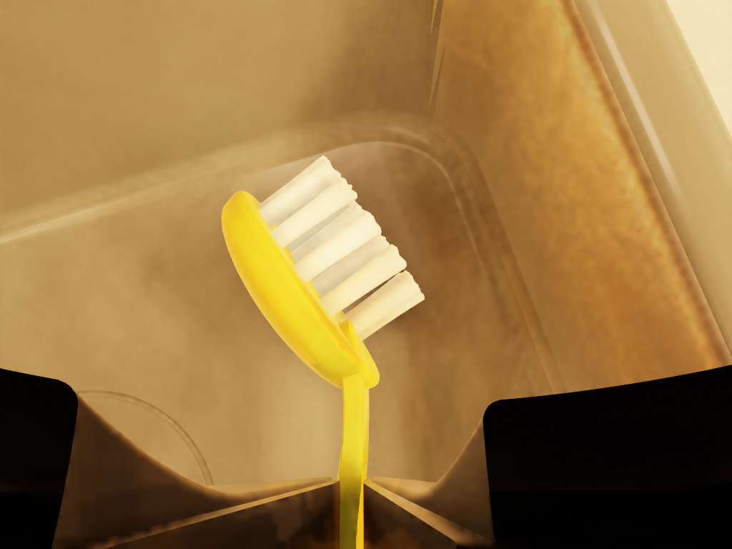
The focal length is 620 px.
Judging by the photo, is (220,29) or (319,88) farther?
(319,88)

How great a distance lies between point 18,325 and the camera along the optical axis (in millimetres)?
142

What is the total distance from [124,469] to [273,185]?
0.13 m

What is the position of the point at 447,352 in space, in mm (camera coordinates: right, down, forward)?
(18, 18, 139)

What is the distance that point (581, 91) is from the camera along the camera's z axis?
86mm

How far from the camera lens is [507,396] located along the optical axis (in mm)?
137

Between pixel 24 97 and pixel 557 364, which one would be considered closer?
pixel 24 97

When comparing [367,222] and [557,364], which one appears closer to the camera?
[367,222]

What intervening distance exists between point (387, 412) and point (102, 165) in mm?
83

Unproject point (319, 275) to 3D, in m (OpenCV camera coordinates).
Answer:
(-0.008, 0.000, 0.103)

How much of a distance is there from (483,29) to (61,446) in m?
0.10

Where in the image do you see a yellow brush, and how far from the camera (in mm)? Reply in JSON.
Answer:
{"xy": [323, 266], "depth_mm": 95}

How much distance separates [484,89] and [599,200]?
0.130 ft

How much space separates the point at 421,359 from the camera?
139 mm

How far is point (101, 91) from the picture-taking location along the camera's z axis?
115mm

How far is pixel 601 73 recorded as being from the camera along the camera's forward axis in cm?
8.2

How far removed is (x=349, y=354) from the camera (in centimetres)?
9.2

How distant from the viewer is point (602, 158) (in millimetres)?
86
